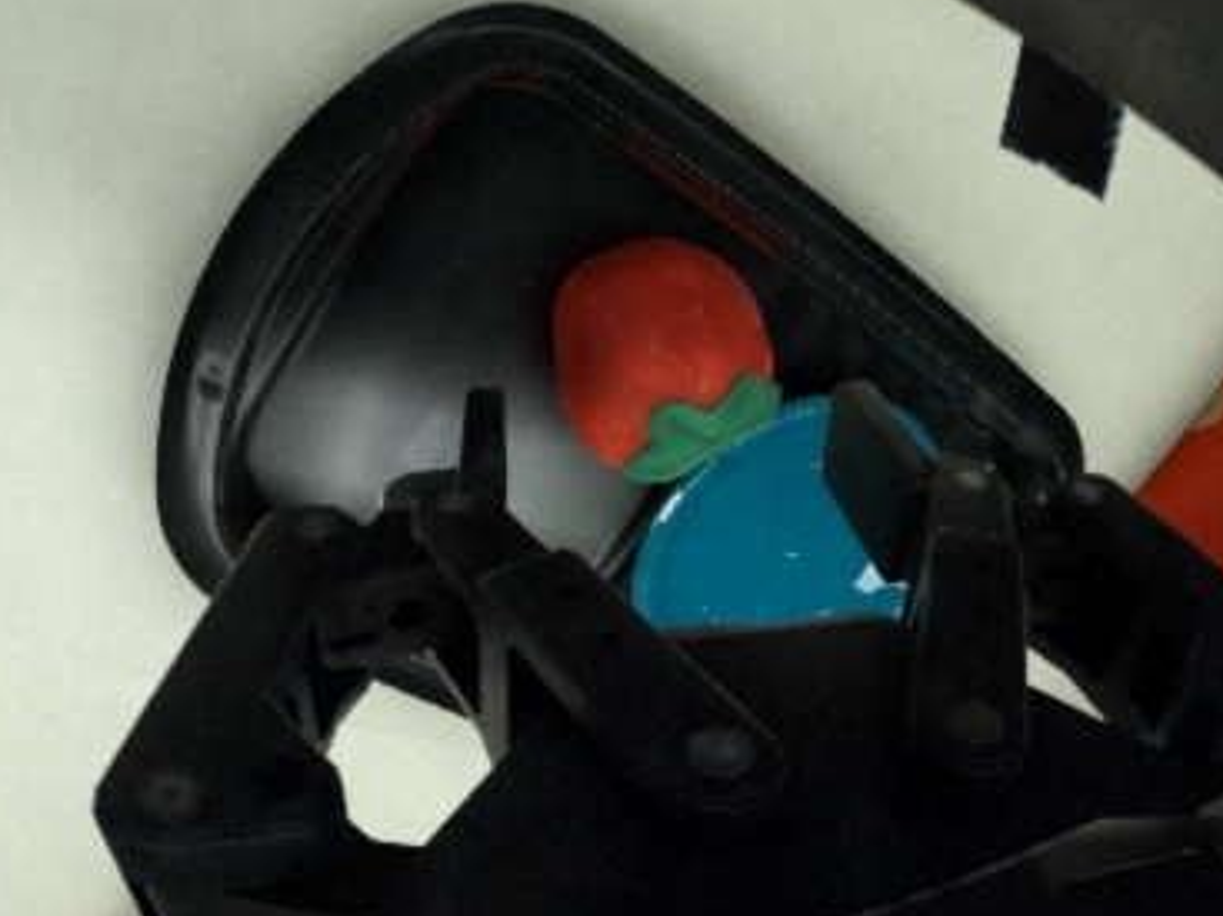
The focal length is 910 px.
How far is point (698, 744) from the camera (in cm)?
7.3
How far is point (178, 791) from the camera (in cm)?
7.2
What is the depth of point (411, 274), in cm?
21.3
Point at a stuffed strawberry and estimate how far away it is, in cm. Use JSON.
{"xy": [641, 391], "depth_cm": 18.6}
